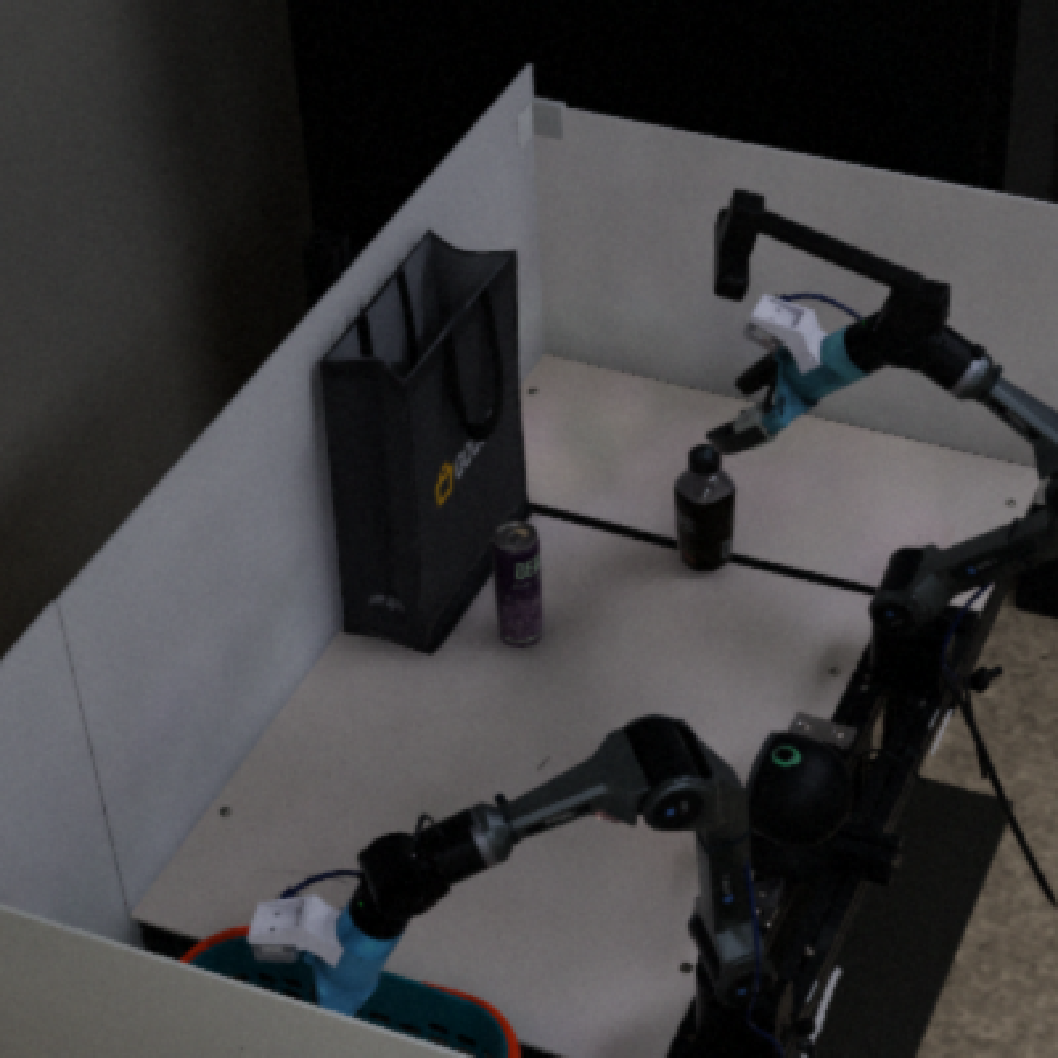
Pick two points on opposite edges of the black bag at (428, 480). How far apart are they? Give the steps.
True size: about 47.4 cm
Edge pixels: (415, 248), (439, 647)
Size in the image = sqrt((439 - 415)^2 + (647 - 248)^2) = 400 px
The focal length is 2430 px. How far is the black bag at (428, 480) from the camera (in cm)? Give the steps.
Distance from the camera = focal length * true size / size in the image = 2430 * 47.4 / 400 = 288.0 cm
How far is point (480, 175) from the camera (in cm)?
300.4
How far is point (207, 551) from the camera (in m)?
2.559
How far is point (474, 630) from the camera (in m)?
2.922
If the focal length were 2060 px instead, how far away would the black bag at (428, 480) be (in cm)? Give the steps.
Distance from the camera = focal length * true size / size in the image = 2060 * 47.4 / 400 = 244.1 cm
